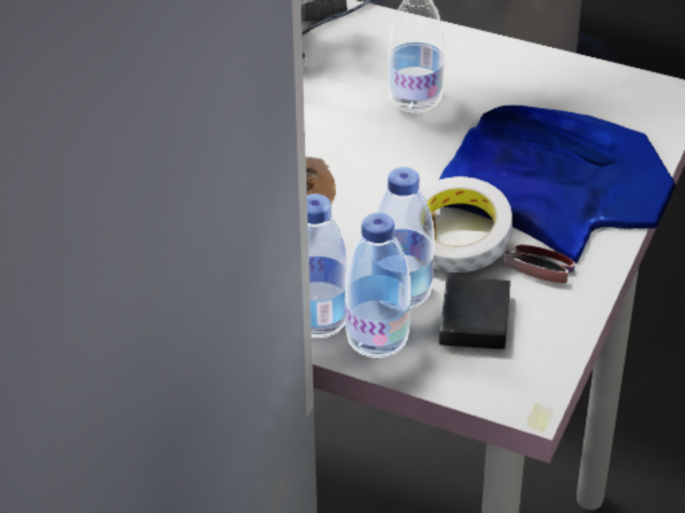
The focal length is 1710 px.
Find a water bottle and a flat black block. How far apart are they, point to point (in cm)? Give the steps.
Water bottle: at (376, 325), depth ≈ 166.7 cm
Flat black block: at (486, 325), depth ≈ 171.3 cm
Offset across the image ≈ 11.1 cm
Depth offset = 171.3 − 166.7 = 4.6 cm
Straight-line distance = √(offset across the image² + depth offset²) = √(11.1² + 4.6²) = 12.0 cm
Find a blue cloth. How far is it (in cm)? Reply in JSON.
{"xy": [539, 164], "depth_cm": 191.0}
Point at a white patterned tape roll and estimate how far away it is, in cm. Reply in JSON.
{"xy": [440, 191], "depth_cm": 183.7}
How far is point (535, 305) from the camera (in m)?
1.762
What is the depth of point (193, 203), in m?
1.304
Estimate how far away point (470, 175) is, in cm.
187.3
